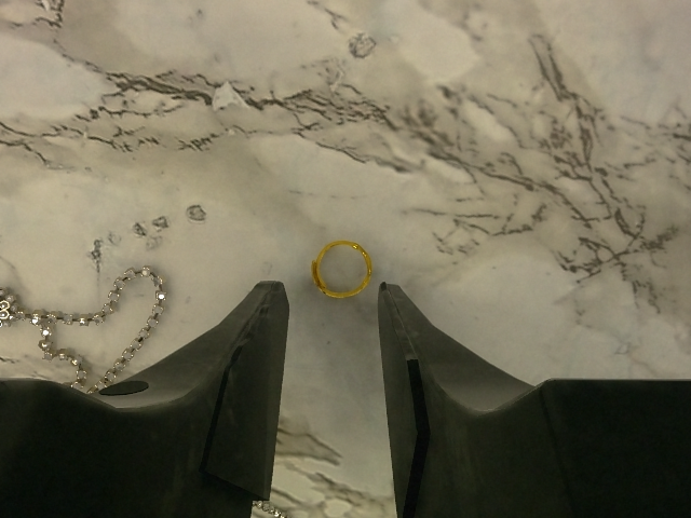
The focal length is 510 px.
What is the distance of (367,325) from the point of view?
0.175 meters

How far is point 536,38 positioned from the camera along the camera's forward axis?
15.2cm

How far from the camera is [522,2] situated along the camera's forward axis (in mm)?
149

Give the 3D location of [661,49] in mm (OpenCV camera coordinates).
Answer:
(94, -62, 153)

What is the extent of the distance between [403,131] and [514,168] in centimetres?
3.7

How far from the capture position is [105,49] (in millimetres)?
152

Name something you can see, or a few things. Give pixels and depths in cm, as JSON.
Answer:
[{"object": "silver necklace", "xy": [82, 319], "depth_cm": 17.0}, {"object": "gold ring", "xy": [366, 257], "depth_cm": 16.5}]

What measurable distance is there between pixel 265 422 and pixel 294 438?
2.80 inches

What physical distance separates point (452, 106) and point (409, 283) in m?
0.058

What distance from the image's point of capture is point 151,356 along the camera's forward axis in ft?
0.583

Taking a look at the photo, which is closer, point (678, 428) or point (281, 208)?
point (678, 428)

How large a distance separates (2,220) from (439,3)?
0.498 feet

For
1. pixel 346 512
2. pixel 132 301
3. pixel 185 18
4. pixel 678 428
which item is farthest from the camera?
pixel 346 512

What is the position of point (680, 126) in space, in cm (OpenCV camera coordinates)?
(10.3, -4.1, 15.8)

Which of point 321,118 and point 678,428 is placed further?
point 321,118

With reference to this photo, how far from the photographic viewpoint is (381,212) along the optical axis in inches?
6.49

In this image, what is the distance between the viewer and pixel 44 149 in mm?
160

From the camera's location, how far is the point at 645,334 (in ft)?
0.577
